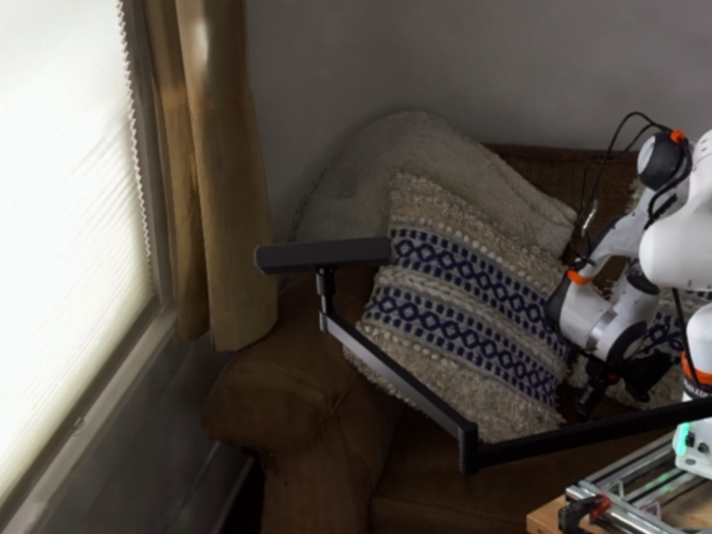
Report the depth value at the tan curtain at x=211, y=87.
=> Its depth is about 9.2 feet.
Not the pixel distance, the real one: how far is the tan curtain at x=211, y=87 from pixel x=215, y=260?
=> I get 1.0 feet.
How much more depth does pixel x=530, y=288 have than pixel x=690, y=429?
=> Close to 2.4 feet.
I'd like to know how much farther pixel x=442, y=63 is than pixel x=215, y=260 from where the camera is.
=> Estimated 2.4 feet.
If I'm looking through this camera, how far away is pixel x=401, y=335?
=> Pixel x=401, y=335 sits about 10.1 feet away.
